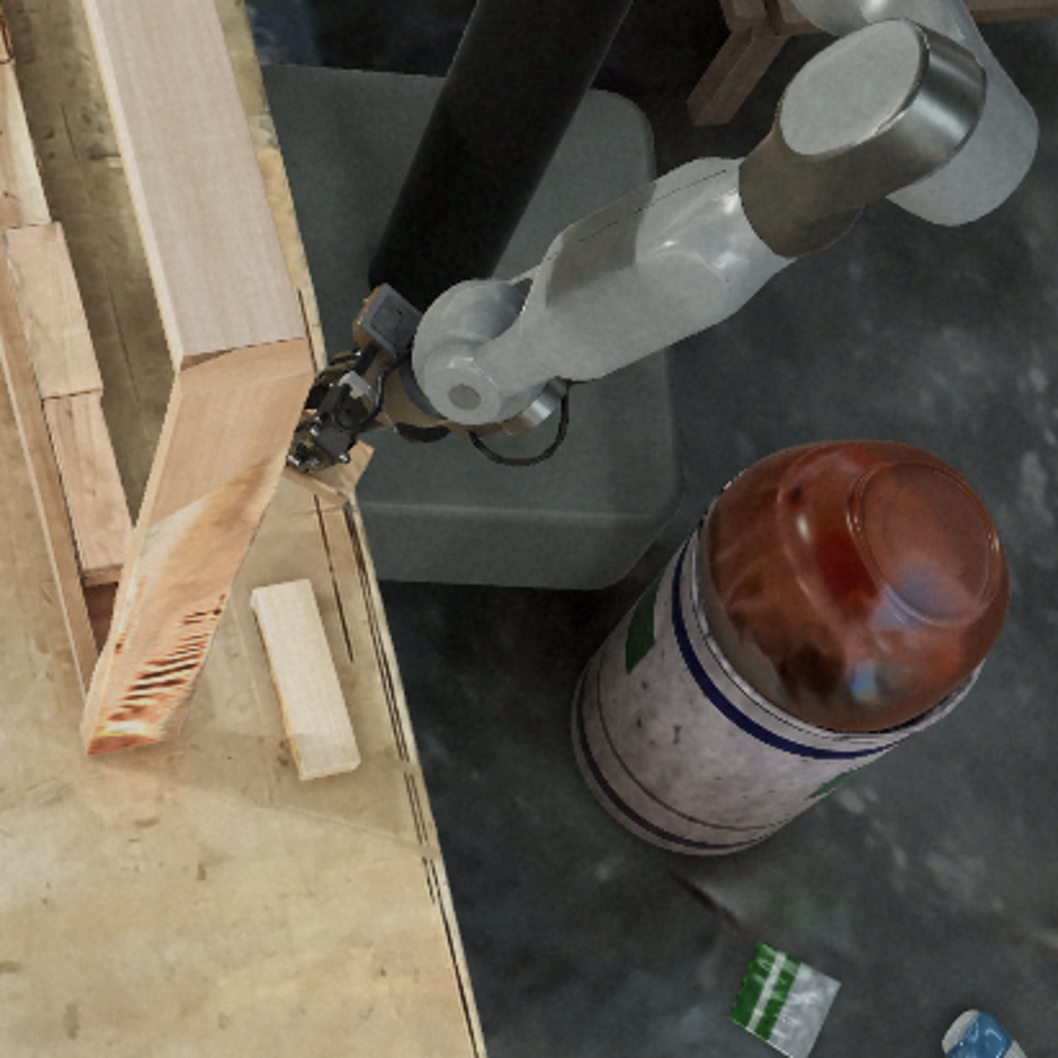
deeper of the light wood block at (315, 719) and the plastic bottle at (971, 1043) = plastic bottle
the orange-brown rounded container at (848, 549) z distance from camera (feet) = 6.9
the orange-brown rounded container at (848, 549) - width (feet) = 0.9
